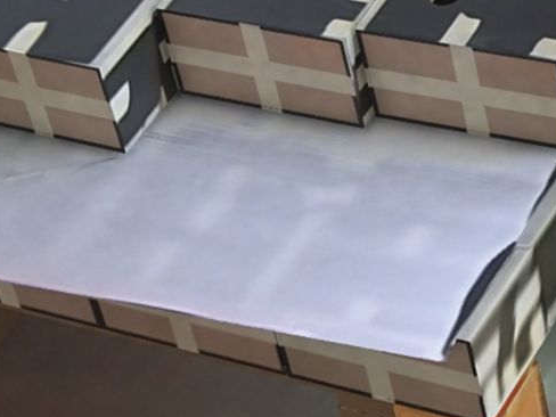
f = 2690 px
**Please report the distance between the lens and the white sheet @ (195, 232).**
8.5 ft

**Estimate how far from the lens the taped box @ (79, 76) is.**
8.7 ft

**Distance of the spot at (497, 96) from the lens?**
8.4 ft

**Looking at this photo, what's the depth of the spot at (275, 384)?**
9.1 ft

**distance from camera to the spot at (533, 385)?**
8.3 ft

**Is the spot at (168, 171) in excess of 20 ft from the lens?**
Nope

